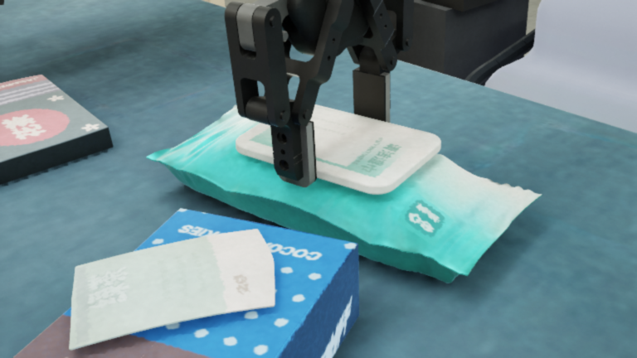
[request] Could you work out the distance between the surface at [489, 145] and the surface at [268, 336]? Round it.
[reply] The distance is about 28 centimetres.
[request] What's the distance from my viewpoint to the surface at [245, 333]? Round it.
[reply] Depth: 30 centimetres.
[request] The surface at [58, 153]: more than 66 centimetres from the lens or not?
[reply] No
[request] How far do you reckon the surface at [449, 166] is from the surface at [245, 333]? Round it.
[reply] Best guess: 18 centimetres.
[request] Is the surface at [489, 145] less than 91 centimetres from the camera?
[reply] Yes
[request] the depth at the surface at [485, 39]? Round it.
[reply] It's roughly 85 centimetres from the lens.
